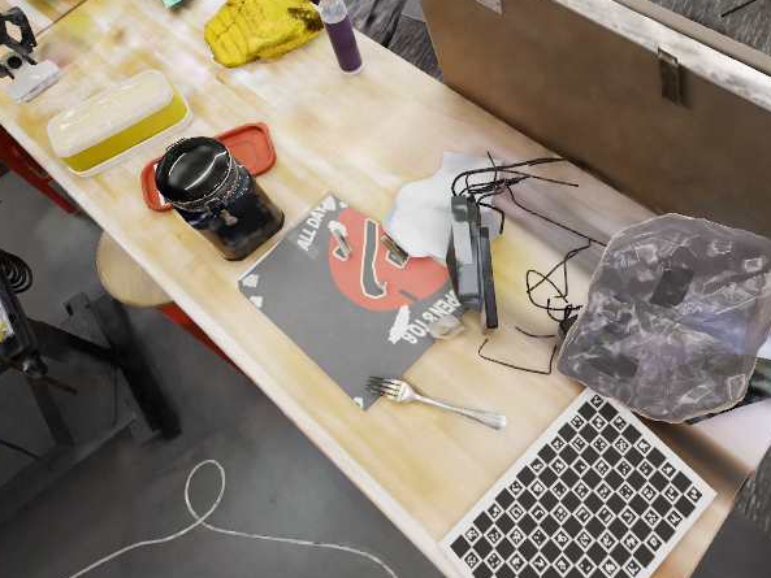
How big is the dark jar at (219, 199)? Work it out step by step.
Real size ≈ 20.7 cm
Edge pixels: (170, 145), (262, 245)
Size in the image = sqrt((262 - 170)^2 + (245 - 145)^2) = 136 px
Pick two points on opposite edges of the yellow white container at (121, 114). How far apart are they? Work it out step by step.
Real size ≈ 12.4 cm
Edge pixels: (102, 91), (134, 154)
Size in the image = sqrt((134 - 102)^2 + (154 - 91)^2) = 71 px
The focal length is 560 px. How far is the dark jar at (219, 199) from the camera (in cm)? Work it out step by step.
Depth = focal length * real size / size in the image = 560 * 20.7 / 136 = 85.2 cm
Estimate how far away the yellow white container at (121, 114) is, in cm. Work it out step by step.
Depth = focal length * real size / size in the image = 560 * 12.4 / 71 = 97.8 cm
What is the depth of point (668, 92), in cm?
60.8
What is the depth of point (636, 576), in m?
0.67
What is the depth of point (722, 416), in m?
0.74
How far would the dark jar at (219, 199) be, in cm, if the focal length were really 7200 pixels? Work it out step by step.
Depth = focal length * real size / size in the image = 7200 * 20.7 / 136 = 1095.9 cm
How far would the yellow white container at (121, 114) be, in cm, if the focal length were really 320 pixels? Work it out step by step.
Depth = focal length * real size / size in the image = 320 * 12.4 / 71 = 55.9 cm
